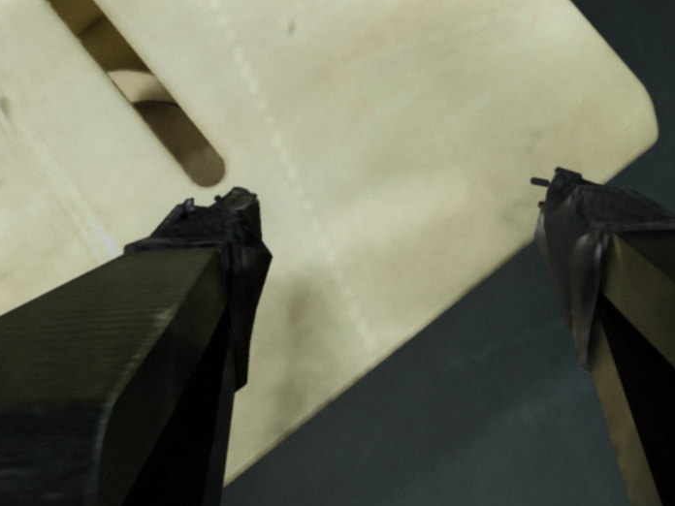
Estimate the extra distance from the camera to point (534,315) compared with point (638,426). Round it.
About 17 cm
I need to know: is point (434,181) nearer the camera than point (193,379) is? Yes or no?
No
Could you figure out which of point (310,479) and point (514,159) is farther away?
Point (310,479)
Checking: how far is point (534,315) from point (75,140)? Round it.
About 16 cm
Point (75,140) — depth? Round it.
About 18 cm
How much distance lies between point (434,181) and point (193,379), point to point? Round it.
About 7 cm
